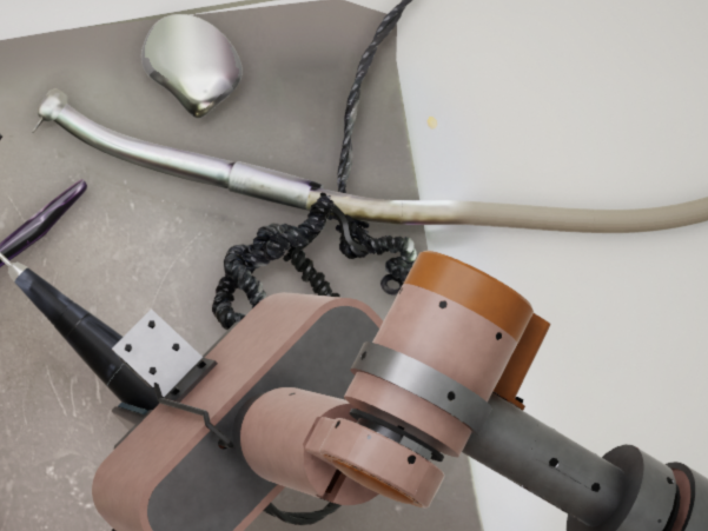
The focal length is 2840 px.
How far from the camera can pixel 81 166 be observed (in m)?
1.547

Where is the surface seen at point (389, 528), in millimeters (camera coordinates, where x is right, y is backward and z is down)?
(19, -1500, 139)

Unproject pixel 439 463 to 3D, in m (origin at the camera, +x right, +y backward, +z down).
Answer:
(0.046, -1.512, 0.105)

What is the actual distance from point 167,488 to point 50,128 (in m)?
0.337

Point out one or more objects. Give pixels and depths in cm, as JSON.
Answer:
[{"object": "black coiled cord", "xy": [352, 227], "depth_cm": 152.7}, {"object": "purple toothbrush", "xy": [21, 236], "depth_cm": 152.4}, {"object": "silver rotary handpiece", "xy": [137, 148], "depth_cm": 153.9}, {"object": "shiny silver rounded blob", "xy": [194, 53], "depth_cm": 154.5}]

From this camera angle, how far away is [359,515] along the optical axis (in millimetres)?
1502

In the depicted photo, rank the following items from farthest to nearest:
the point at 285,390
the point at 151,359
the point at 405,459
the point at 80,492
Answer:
the point at 80,492
the point at 151,359
the point at 285,390
the point at 405,459

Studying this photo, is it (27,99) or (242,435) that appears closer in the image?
(242,435)

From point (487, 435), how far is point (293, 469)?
89 millimetres

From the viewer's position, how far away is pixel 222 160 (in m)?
1.540

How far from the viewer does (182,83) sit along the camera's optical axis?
5.054ft

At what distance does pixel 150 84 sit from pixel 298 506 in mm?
250

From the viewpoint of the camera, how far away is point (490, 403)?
3.859 ft

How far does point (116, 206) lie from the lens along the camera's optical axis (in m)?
1.542

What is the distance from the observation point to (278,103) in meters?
1.564

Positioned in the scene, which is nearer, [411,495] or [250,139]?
[411,495]

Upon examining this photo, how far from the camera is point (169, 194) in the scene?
1.545 metres

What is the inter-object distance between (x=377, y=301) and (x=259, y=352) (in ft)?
0.766
